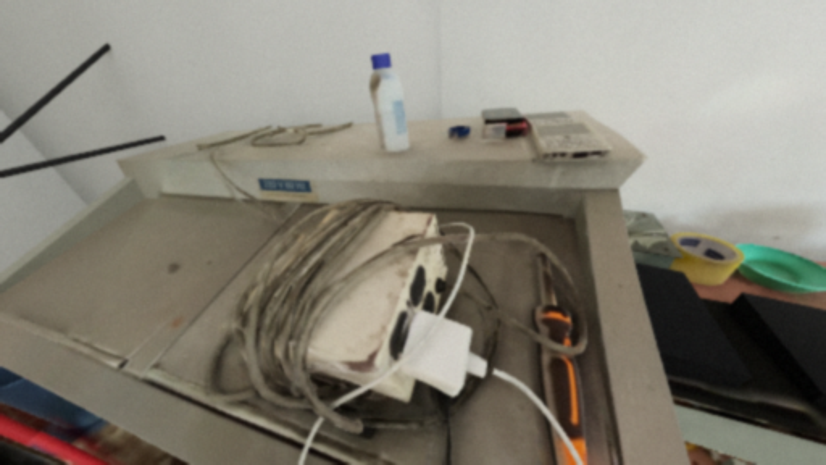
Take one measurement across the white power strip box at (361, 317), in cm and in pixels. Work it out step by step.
True size ~ 19.0 cm
Edge pixels: (332, 424), (394, 202)
Size in the image = sqrt((394 - 332)**2 + (424 - 202)**2) = 230 px
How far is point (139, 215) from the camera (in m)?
0.597
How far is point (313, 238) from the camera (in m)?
0.227
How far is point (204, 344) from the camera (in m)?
0.309
